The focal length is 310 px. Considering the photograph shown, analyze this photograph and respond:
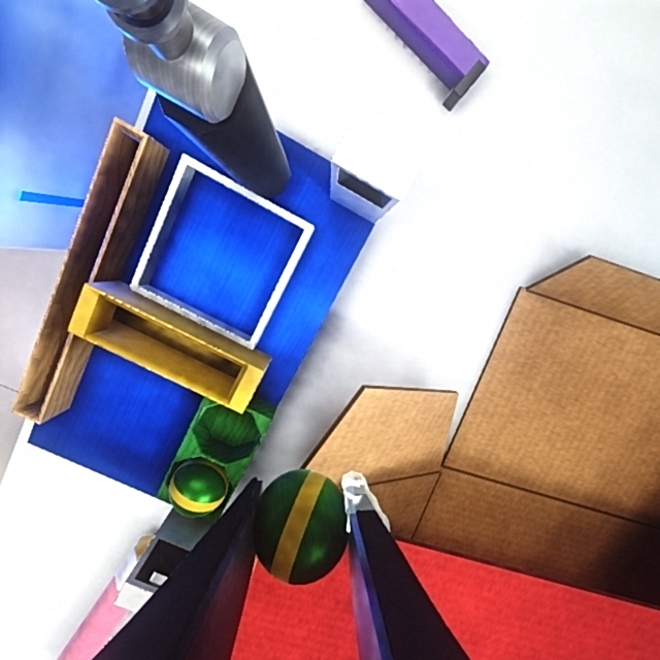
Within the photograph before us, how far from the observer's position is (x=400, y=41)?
0.496ft

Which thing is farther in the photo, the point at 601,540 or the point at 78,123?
the point at 78,123

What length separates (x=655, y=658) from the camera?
14.4 centimetres

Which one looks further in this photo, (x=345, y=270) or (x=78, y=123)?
(x=78, y=123)

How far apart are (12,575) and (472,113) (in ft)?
1.35

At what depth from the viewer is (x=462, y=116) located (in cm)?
15.8

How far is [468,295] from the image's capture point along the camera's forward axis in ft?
0.58

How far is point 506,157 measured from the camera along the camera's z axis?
0.532 ft

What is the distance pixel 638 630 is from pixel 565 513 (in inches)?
2.60

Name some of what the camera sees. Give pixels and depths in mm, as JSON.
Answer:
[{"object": "green egg-shaped ball", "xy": [290, 546], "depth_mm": 75}, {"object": "purple block", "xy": [441, 45], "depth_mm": 139}, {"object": "blue stand", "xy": [178, 350], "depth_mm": 156}]

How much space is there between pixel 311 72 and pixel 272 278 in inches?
4.14

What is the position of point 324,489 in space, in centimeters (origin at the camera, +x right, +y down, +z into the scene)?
(-0.2, 4.4, 8.4)

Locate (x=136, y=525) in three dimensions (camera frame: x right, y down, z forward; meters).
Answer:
(-0.130, 0.131, 0.207)

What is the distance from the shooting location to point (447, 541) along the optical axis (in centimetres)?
20.7

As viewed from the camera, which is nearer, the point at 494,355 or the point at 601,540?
the point at 494,355

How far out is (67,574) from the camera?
215 millimetres

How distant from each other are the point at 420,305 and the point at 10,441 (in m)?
1.42

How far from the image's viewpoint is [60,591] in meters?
0.22
